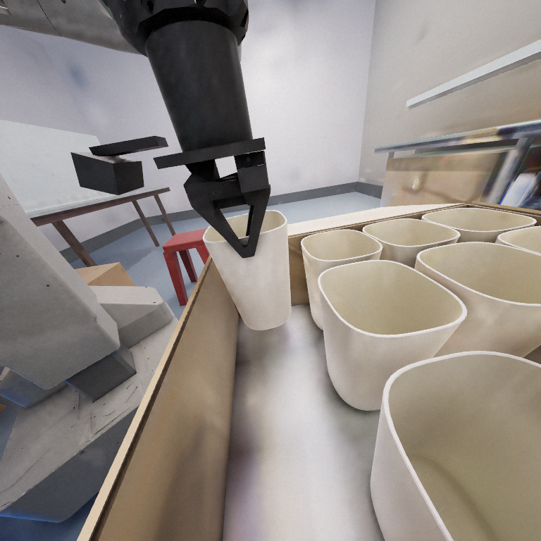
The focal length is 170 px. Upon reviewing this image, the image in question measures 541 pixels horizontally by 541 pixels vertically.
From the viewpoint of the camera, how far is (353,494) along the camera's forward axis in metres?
0.170

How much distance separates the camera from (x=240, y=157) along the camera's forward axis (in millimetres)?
111

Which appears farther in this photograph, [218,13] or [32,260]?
[32,260]

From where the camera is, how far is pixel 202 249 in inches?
45.03

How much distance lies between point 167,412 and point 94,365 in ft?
2.039

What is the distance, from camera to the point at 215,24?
94mm

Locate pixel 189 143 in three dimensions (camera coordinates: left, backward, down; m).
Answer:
(0.056, -0.119, -0.088)

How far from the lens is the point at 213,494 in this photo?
161 millimetres

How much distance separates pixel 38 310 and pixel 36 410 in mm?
430

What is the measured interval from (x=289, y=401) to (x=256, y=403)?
0.048 metres

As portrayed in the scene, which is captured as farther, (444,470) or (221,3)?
(444,470)

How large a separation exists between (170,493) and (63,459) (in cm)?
64.1

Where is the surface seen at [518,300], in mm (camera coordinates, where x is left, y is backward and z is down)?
(-280, -195, 34)

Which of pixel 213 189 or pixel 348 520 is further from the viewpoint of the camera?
pixel 348 520

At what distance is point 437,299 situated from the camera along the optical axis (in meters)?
0.165

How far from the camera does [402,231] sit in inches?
12.68

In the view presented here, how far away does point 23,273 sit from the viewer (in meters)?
0.367
